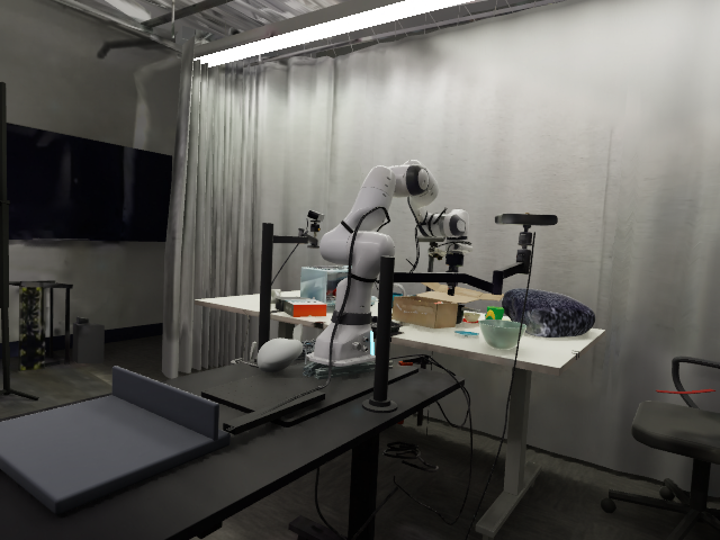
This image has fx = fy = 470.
[INFO] which farther the dark grey slab @ (92, 440) or the brown cardboard box @ (464, 295): the brown cardboard box
[INFO] pixel (494, 145) z-depth: 2.74 m
[INFO] the light green bowl @ (491, 329) range from camera: 1.64 m
[INFO] the light grey ovoid @ (281, 353) depth value: 1.33 m
[INFO] pixel (321, 186) depth from viewpoint: 3.49 m
[INFO] pixel (646, 457)-pixel (367, 434) closer to camera: pixel (367, 434)
